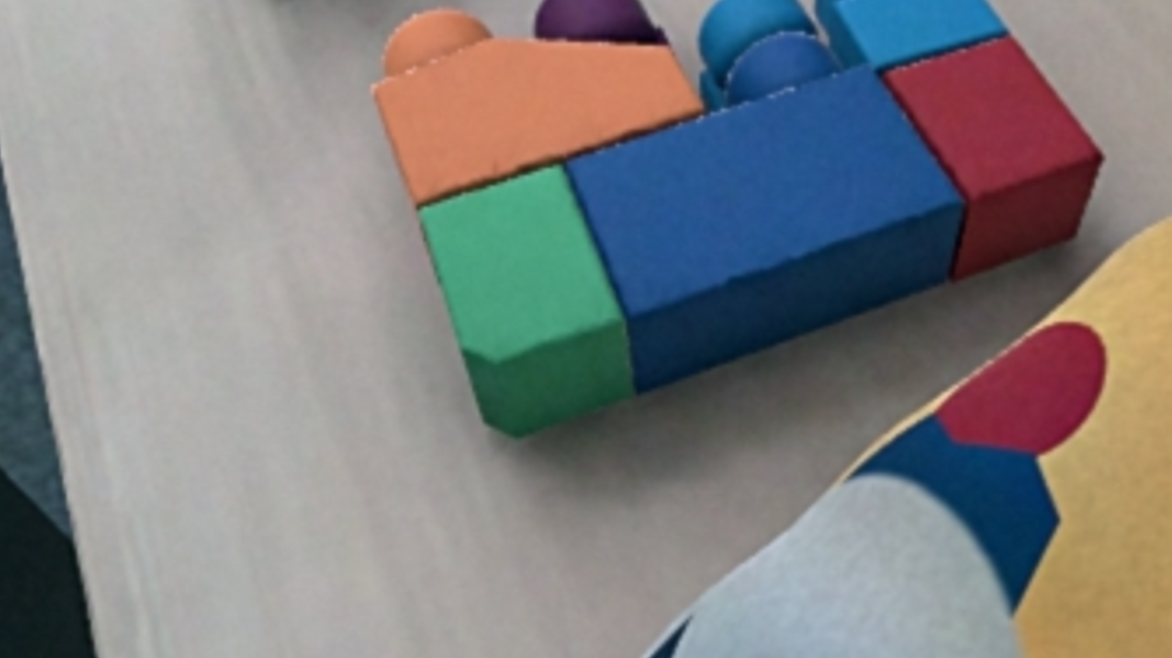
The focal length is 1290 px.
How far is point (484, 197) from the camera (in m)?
0.26
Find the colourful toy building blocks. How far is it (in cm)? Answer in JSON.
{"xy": [596, 299], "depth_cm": 24.0}
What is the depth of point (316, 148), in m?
0.31
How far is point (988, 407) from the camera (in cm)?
16.5
